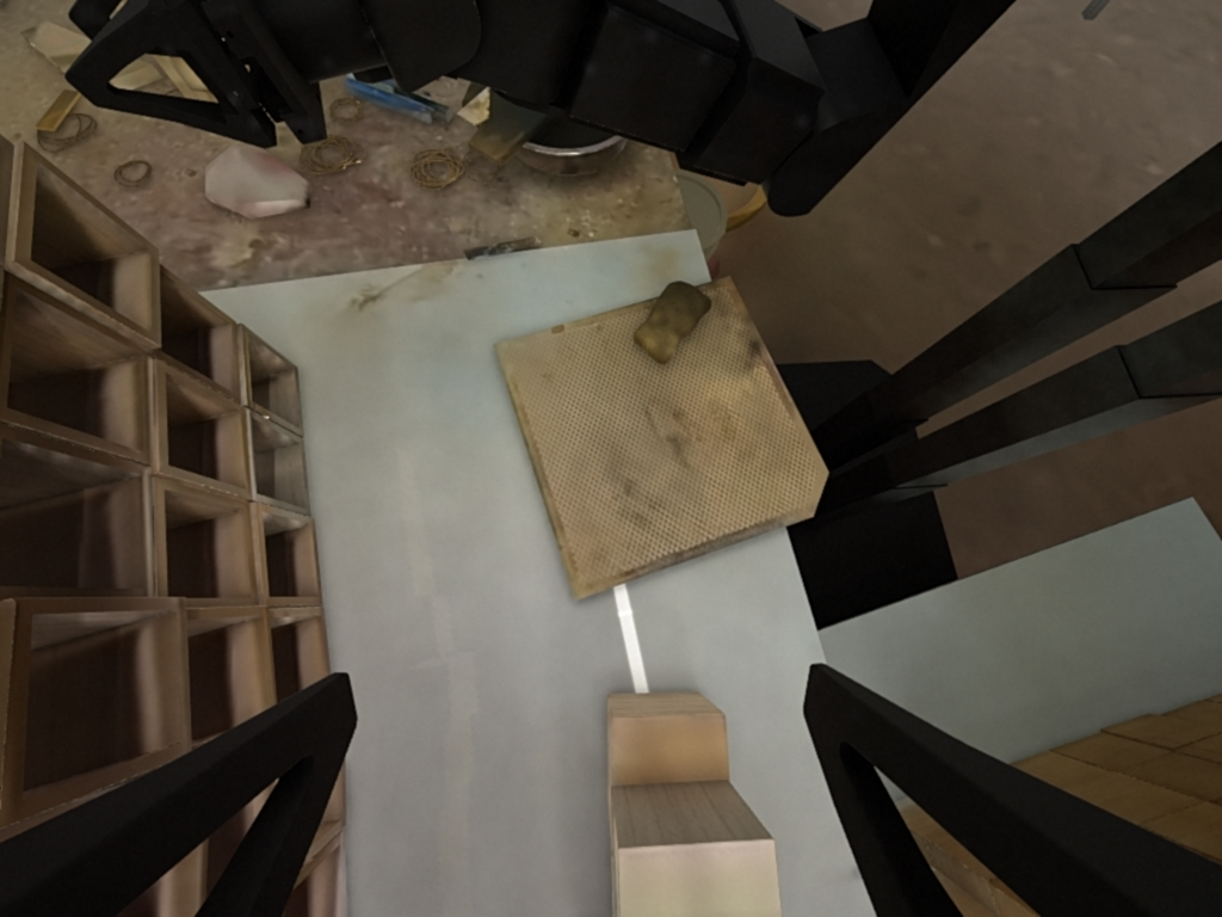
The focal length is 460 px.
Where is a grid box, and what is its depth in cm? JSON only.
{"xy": [129, 719], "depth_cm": 24.9}
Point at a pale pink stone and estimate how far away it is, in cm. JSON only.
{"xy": [242, 173], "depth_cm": 57.3}
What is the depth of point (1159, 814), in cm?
48.3
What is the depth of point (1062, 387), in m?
0.387
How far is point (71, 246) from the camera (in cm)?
31.7
